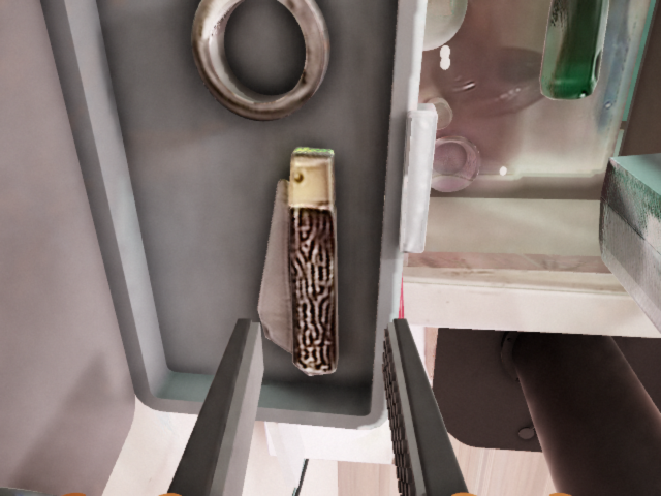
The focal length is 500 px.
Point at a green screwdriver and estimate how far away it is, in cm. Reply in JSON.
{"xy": [572, 72], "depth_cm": 21.1}
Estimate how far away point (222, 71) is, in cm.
16.7
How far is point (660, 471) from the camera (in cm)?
52.9
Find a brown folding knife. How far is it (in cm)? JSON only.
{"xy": [293, 327], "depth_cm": 21.1}
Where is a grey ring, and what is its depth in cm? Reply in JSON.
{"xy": [318, 37], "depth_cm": 15.3}
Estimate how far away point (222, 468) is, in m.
0.112
